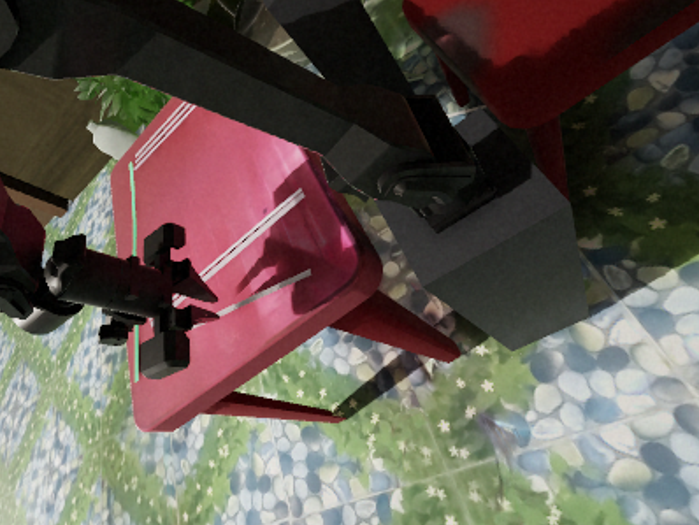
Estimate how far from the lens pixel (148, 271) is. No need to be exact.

Roughly 41 centimeters

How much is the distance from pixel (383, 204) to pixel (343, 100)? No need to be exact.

Roughly 19 centimeters

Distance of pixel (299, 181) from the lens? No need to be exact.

Roughly 53 centimeters

